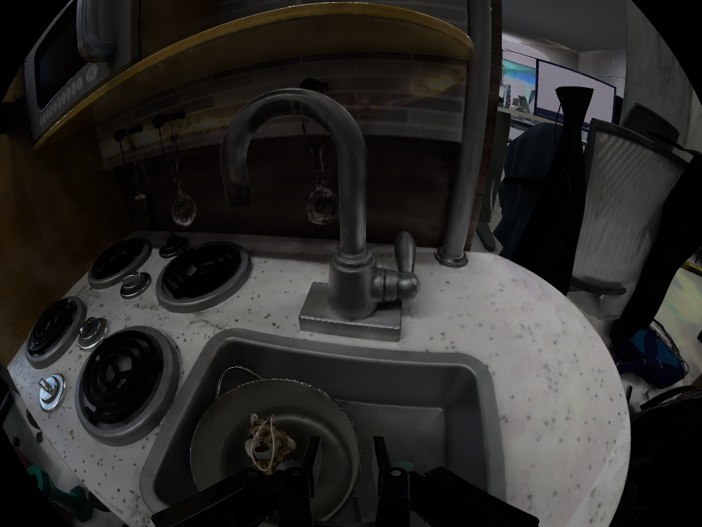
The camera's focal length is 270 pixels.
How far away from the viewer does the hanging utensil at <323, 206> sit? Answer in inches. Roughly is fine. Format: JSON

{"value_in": 11}

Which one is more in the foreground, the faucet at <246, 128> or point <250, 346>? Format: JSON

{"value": "faucet at <246, 128>"}

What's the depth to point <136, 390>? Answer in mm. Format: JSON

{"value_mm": 151}

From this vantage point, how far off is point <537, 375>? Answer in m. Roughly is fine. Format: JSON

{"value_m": 0.18}

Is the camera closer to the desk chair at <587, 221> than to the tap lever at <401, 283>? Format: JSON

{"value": false}

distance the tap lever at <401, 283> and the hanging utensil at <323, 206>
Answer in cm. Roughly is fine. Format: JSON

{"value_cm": 12}

